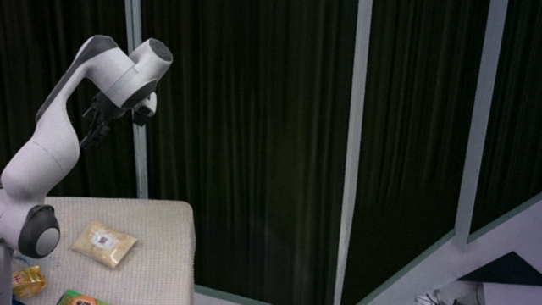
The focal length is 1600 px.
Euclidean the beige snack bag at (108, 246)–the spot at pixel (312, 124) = 0.6 m
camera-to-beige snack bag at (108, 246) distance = 4.2 m
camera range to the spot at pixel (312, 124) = 4.3 m
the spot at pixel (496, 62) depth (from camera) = 4.6 m
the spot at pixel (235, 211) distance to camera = 4.7 m
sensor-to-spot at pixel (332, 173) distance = 4.5 m
